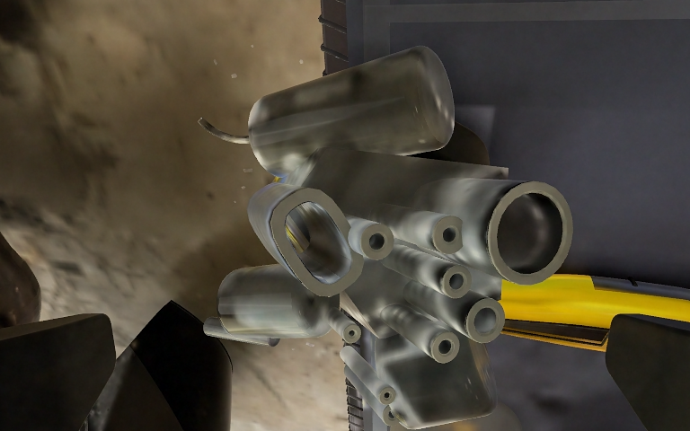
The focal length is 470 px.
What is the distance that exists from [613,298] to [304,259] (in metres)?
0.100

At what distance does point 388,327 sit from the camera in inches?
4.27

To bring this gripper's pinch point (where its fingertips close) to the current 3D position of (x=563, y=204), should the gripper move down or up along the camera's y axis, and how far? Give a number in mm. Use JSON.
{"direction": "up", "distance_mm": 22}

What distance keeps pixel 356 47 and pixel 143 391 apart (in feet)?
1.154

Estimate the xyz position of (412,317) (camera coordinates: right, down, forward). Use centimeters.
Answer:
(1.4, 2.1, 9.6)

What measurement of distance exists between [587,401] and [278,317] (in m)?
0.149

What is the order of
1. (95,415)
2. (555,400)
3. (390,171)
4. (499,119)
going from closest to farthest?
(390,171), (499,119), (555,400), (95,415)

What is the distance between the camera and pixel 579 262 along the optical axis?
0.503 ft

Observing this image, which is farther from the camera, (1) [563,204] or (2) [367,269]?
(2) [367,269]

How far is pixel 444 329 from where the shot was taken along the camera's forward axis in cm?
8.8

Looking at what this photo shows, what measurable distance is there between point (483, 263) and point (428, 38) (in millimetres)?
75

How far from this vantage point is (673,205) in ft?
0.446

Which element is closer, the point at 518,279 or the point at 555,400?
the point at 518,279

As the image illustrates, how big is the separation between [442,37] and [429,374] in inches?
3.29

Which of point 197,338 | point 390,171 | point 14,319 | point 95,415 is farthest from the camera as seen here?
point 197,338

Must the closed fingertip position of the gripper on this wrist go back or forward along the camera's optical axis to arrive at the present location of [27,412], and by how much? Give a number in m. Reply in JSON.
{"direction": "back", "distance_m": 0.021}

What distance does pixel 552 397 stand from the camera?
192mm

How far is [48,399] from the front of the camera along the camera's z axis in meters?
0.065

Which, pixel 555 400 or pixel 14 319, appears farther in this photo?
pixel 14 319

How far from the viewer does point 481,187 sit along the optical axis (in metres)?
0.075

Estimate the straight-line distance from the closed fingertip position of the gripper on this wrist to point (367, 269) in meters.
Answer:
0.023

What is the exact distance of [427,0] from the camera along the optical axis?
0.389 feet

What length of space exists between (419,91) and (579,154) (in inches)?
2.64

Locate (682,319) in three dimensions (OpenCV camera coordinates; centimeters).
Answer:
(9.8, 3.0, 13.8)

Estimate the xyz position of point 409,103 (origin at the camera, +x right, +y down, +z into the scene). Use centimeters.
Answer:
(1.2, -2.2, 9.1)

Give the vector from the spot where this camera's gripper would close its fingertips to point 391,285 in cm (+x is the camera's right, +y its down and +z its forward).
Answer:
(0.7, -0.5, 2.1)

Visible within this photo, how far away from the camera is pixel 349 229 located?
0.266 ft
